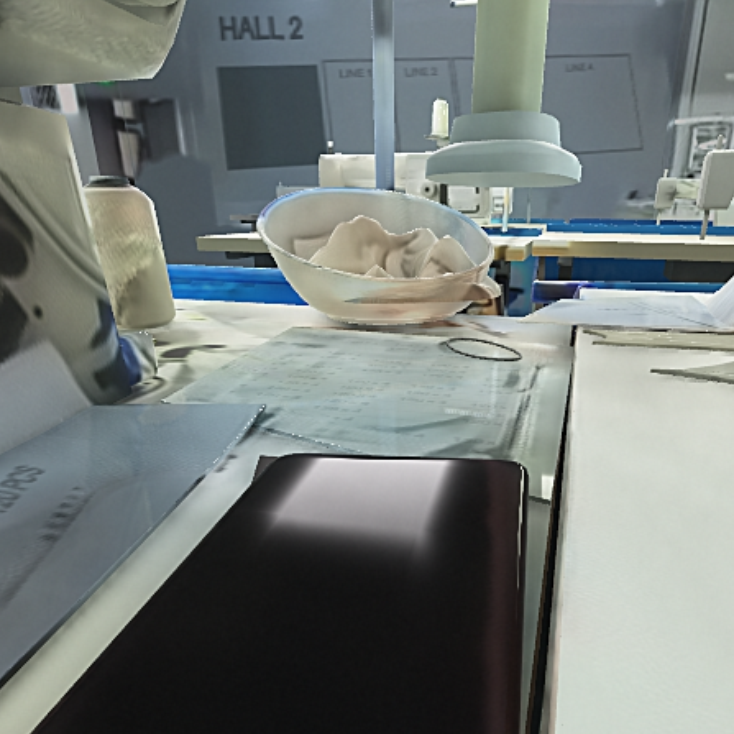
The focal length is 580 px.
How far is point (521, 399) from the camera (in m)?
0.27
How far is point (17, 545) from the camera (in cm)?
15.2
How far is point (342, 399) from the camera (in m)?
0.27
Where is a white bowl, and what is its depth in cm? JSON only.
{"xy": [286, 238], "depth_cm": 47.2}
